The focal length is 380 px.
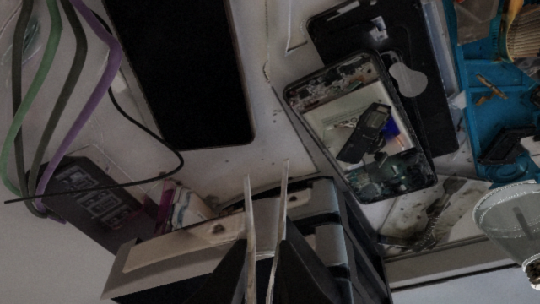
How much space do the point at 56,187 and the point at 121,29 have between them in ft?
0.591

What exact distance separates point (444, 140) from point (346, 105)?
3.89 inches

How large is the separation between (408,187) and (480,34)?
15.2cm

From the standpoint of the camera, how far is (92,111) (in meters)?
0.220

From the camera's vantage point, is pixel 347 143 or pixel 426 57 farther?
pixel 347 143

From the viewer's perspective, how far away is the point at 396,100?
0.283 m

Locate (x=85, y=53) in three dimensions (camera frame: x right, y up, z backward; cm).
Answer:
(-10.9, 5.8, -22.3)

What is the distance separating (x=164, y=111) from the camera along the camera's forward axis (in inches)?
11.82

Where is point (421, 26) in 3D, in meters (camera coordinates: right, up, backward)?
(0.101, 0.084, -0.254)

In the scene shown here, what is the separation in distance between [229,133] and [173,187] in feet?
0.323

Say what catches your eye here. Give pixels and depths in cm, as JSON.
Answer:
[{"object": "metal tweezers", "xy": [249, 203], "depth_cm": 9.5}]

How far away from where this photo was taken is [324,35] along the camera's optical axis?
0.261 metres

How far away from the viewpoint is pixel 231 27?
25.1 cm

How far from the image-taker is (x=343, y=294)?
279 mm

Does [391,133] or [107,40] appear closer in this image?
[107,40]

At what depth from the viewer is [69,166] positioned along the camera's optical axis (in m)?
0.332

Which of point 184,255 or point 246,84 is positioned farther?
point 246,84

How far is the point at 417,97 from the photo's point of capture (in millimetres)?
293
